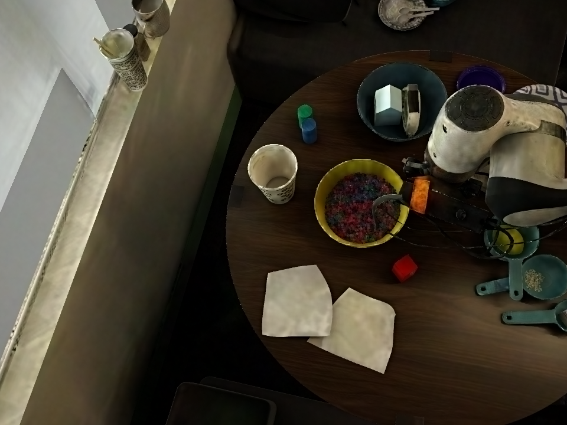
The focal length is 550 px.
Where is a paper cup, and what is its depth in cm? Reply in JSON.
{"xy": [264, 172], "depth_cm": 107.9}
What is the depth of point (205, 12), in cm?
180.2
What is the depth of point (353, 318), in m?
1.011
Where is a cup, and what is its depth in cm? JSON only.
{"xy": [114, 38], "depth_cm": 135.1}
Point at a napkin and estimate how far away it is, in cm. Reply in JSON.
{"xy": [358, 324], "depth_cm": 100.6}
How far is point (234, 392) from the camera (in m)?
1.486
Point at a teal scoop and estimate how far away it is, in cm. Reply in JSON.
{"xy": [535, 317], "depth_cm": 95.7}
